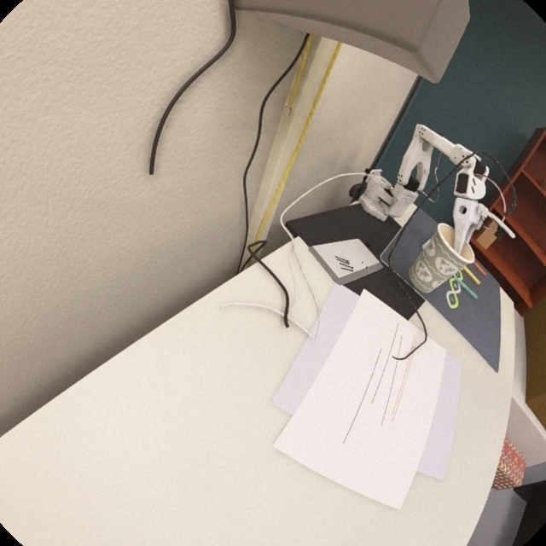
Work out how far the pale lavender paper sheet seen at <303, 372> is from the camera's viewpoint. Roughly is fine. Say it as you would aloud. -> Twenty-nine centimetres
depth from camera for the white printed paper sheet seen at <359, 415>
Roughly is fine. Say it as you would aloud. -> Twenty-seven centimetres
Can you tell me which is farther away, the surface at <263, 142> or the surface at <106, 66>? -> The surface at <263, 142>
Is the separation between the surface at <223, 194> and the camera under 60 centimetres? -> Yes
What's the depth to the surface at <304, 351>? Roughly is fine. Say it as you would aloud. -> Thirty-one centimetres
